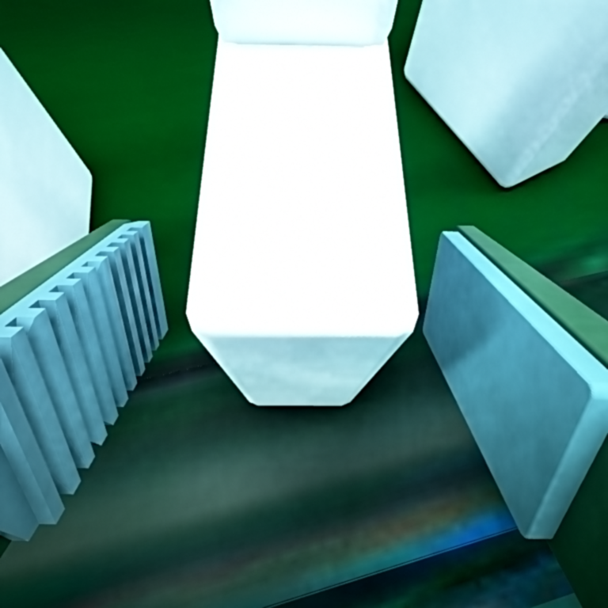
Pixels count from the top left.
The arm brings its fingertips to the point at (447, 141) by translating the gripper 5.0 centimetres right, 1.9 centimetres up and 7.1 centimetres forward.
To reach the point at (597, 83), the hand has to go right.
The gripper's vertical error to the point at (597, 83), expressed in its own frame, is 3.6 centimetres up.
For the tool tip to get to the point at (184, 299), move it 3.1 centimetres left, 1.7 centimetres down and 2.5 centimetres forward.
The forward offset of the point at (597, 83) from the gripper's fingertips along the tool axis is 3.1 centimetres.
